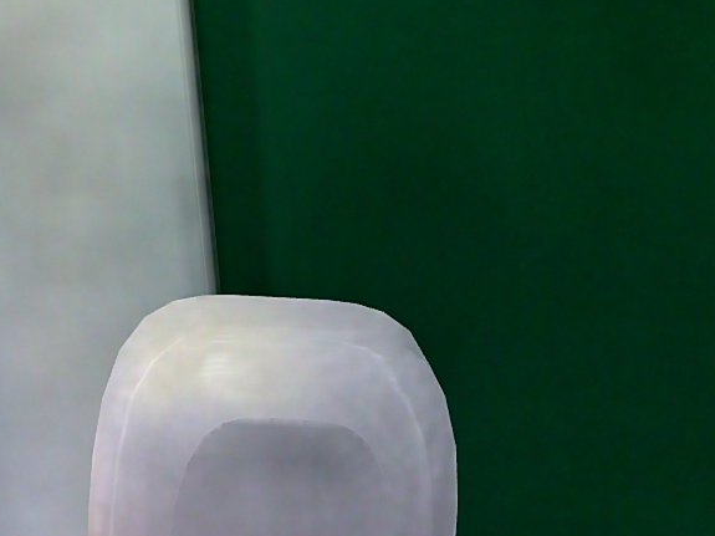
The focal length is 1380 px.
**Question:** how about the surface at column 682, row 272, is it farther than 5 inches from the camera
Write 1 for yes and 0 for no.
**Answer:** 1

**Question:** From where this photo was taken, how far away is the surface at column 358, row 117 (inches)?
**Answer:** 6.7

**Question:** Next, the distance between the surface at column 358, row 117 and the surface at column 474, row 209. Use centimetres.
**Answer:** 1.9

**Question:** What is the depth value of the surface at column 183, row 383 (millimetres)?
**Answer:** 98

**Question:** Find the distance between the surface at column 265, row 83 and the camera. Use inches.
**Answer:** 6.6

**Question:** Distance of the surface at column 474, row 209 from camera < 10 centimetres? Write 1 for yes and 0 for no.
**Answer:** 0

